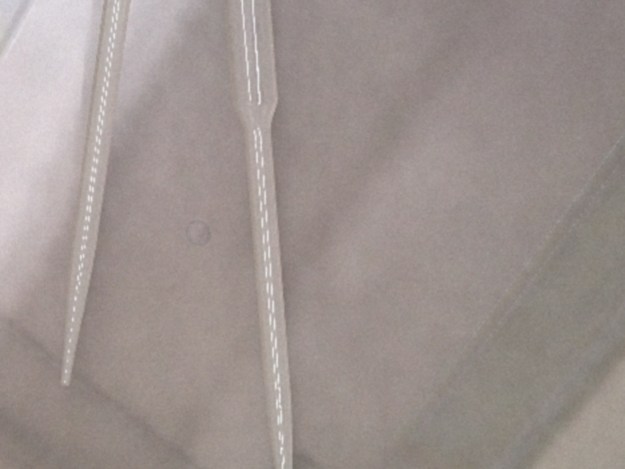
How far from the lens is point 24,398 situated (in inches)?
12.88

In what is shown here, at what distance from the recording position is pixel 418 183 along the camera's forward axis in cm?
28.9

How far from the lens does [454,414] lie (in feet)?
0.977

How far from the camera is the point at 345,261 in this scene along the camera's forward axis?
296 millimetres

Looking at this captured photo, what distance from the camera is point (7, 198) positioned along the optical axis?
0.316 metres

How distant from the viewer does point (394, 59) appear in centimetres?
28.5

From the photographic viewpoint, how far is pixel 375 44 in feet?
0.937

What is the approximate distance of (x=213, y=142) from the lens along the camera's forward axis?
0.299m

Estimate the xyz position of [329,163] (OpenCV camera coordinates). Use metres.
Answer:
(0.004, -0.016, 0.293)

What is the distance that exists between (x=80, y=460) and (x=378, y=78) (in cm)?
12.7

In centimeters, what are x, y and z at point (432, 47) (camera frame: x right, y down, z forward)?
(2.6, -4.1, 28.3)

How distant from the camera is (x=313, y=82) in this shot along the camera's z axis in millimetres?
291

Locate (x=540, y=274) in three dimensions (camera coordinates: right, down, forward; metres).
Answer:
(0.051, 0.009, 0.287)
